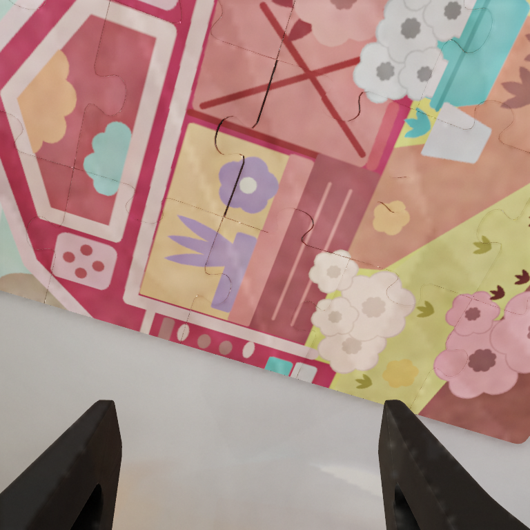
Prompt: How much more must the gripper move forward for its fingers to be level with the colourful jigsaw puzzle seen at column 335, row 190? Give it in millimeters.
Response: 93 mm.

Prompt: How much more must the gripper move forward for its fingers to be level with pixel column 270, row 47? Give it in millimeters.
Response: 99 mm.

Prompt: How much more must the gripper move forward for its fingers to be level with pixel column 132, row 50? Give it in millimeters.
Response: 100 mm.

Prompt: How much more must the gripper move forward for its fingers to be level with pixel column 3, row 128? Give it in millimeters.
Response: 98 mm.

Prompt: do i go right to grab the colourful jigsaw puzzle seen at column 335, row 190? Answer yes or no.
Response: Yes.

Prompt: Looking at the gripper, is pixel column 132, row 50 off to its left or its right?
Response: Left.

